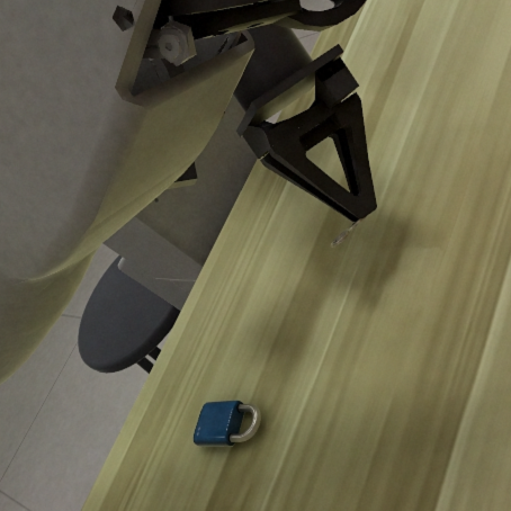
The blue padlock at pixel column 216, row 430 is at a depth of 52.1 centimeters.
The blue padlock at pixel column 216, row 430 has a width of 3.5 centimeters.
